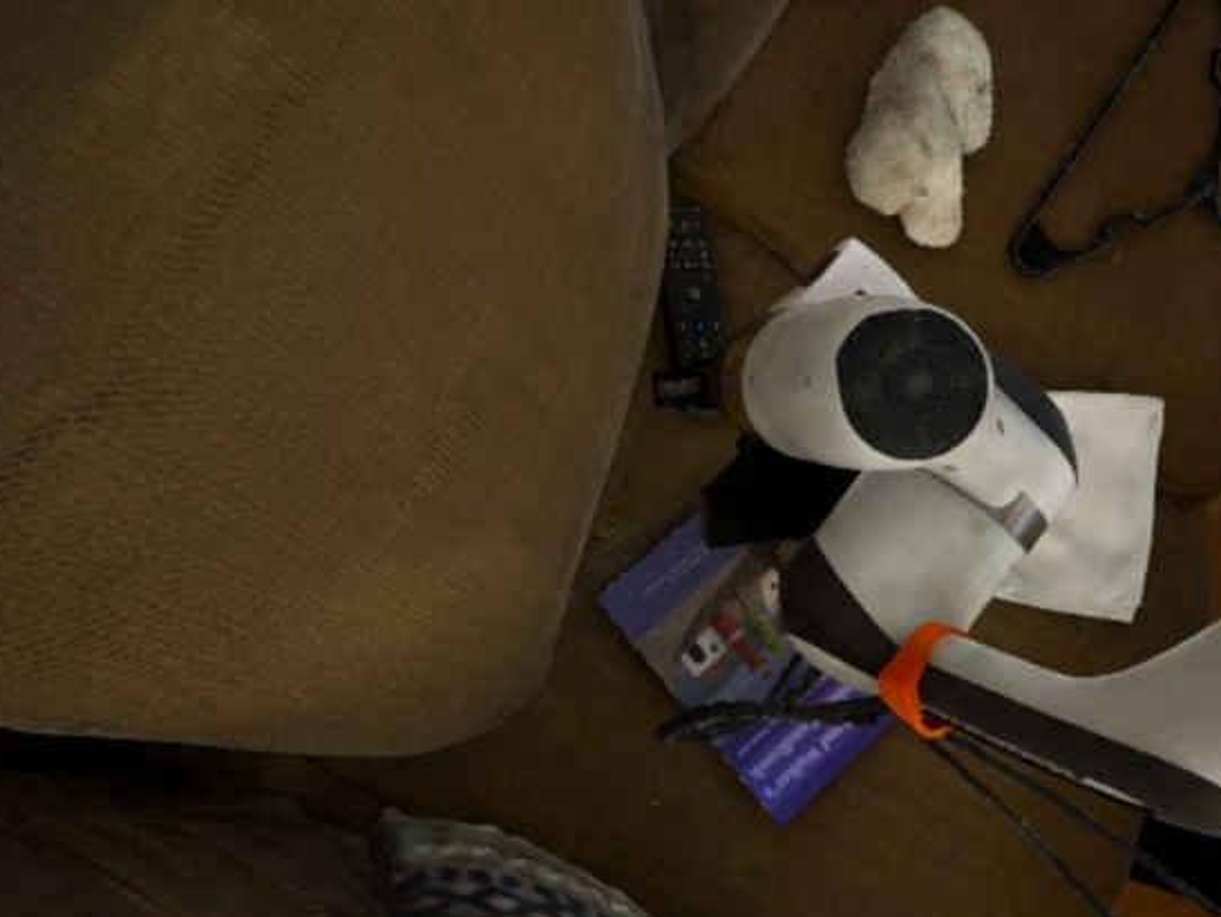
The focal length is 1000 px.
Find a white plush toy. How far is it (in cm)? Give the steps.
Location: (951, 88)
Endpoints: (896, 212), (957, 13)
Span in pixels = sqrt((957 - 896)^2 + (212 - 13)^2) = 208 px
True span ≈ 16.7 cm
Depth = focal length * true span / span in pixels = 1000 * 16.7 / 208 = 80.3 cm
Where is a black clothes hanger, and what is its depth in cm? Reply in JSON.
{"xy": [1027, 244], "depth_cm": 87.7}
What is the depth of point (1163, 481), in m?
0.936
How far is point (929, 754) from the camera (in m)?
0.809
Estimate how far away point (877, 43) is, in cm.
86.8
